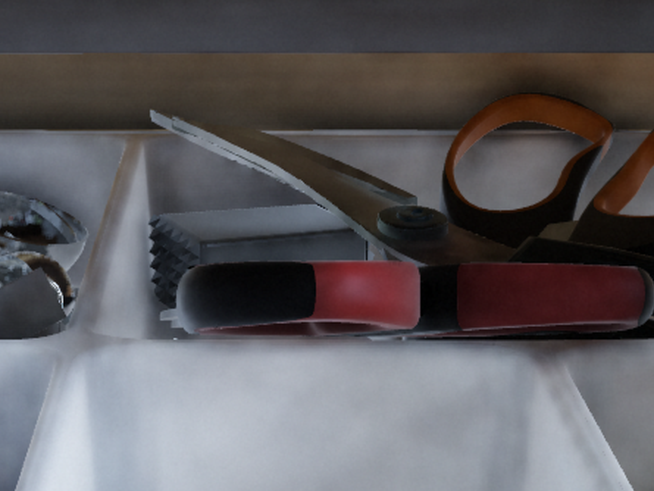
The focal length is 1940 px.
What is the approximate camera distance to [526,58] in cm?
61.0

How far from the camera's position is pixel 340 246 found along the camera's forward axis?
56.1 centimetres

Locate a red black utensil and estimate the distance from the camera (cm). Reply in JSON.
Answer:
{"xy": [628, 297], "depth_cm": 36.4}

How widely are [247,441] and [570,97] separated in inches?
10.45

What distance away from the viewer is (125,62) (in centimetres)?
60.4

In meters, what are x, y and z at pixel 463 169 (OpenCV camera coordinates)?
(0.043, -0.024, 0.606)

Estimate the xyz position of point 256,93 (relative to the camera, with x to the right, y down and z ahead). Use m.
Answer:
(-0.022, -0.048, 0.608)

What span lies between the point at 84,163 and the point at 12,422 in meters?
0.232

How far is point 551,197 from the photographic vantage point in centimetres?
55.3

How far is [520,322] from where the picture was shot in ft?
1.213

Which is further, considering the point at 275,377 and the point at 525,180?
the point at 525,180

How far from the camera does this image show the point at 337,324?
0.391 meters

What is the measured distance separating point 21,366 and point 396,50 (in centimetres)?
9.6

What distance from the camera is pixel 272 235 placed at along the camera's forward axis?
0.553 meters

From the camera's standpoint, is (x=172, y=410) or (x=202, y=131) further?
(x=202, y=131)

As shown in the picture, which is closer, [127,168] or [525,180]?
[127,168]

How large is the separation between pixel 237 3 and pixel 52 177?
0.762 ft

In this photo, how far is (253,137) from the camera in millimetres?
545
